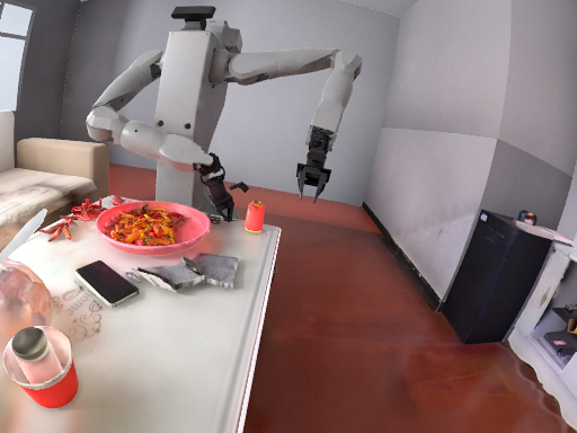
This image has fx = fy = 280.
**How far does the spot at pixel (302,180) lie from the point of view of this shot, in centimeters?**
79.1cm.

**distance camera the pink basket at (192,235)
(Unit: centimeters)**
83.0cm.

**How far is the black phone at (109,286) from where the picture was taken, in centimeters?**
49.8cm.

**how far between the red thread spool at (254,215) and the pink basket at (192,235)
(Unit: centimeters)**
22.1cm.

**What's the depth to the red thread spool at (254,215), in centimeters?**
93.8cm.

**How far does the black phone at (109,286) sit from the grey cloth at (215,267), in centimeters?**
26.3cm.

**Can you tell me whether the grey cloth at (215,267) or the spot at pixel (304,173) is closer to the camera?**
The grey cloth at (215,267).

